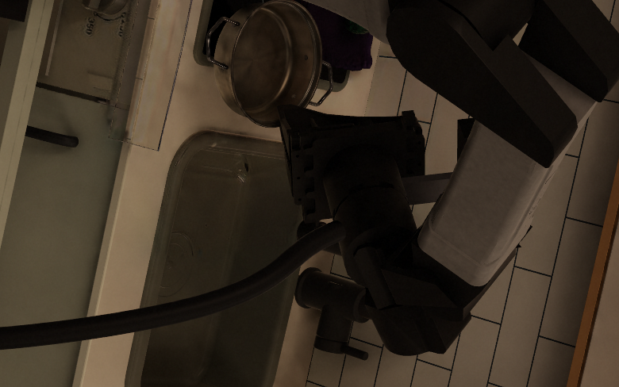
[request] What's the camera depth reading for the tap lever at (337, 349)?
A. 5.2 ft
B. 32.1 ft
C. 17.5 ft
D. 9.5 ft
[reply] A
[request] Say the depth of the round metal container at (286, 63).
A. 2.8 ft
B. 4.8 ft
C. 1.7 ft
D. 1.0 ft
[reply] B
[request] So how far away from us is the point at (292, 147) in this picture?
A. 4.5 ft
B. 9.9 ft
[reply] A
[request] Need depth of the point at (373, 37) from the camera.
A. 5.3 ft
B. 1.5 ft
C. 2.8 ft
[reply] A
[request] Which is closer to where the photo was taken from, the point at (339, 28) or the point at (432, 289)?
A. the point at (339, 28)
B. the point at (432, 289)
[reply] B
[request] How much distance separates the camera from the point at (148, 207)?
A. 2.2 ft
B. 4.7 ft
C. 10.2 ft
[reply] B
